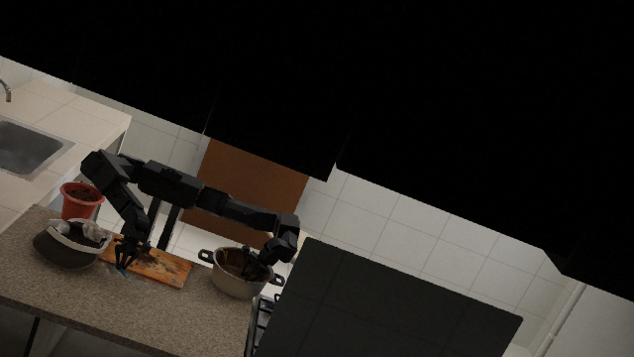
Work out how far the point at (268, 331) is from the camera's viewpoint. About 2.09m.
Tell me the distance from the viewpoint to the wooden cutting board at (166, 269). About 2.50m.
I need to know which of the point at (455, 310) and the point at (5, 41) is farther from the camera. The point at (455, 310).
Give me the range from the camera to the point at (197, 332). About 2.23m.
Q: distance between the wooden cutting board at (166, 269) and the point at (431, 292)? About 1.04m.
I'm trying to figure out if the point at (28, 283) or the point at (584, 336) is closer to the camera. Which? The point at (28, 283).
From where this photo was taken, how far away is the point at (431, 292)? About 2.04m.
